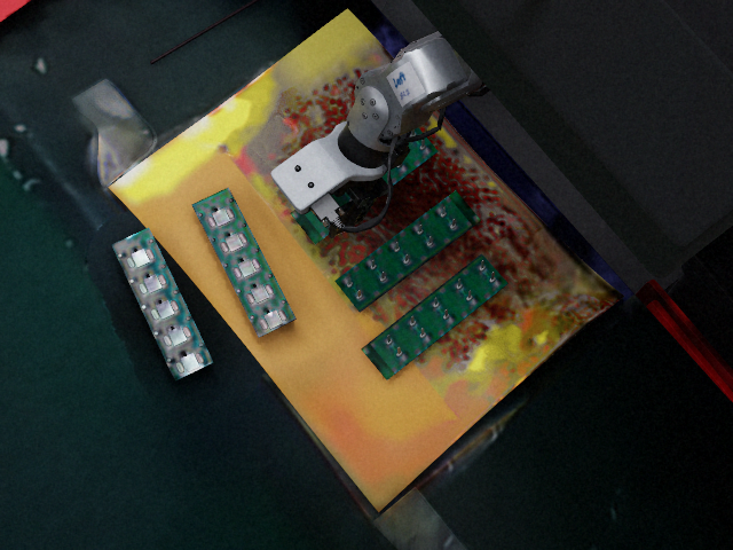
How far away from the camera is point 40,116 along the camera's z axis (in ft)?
4.514

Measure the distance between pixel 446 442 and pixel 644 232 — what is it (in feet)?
2.478

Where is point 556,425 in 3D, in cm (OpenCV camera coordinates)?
(18.4, 14.6, 127.9)

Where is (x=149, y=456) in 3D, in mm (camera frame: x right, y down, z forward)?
(-210, 175, 1270)

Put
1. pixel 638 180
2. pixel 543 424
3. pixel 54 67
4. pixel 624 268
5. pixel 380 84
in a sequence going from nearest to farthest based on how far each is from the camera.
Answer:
pixel 638 180, pixel 380 84, pixel 543 424, pixel 54 67, pixel 624 268

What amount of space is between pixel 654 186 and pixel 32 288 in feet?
3.020

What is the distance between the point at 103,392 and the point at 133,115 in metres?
0.295

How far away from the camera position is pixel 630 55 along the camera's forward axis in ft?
1.755

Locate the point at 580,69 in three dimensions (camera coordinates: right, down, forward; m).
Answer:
(0.087, -0.083, 0.533)

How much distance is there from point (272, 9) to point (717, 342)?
2.347 ft

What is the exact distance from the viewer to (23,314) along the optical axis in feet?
4.305

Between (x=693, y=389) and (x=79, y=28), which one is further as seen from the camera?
(x=79, y=28)

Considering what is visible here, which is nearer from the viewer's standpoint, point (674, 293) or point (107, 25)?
point (107, 25)

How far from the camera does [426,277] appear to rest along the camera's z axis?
131.4 cm

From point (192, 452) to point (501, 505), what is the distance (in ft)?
0.987

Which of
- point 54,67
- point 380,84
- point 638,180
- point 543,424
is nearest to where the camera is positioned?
point 638,180

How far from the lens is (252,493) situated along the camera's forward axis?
126.0 cm

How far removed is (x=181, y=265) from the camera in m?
1.326

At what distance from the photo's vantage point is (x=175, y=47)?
1395mm

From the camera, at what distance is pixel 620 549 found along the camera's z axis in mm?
1244

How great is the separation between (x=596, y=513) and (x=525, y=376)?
14.6cm

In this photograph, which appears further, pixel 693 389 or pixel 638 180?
pixel 693 389

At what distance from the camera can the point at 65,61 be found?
139.5cm
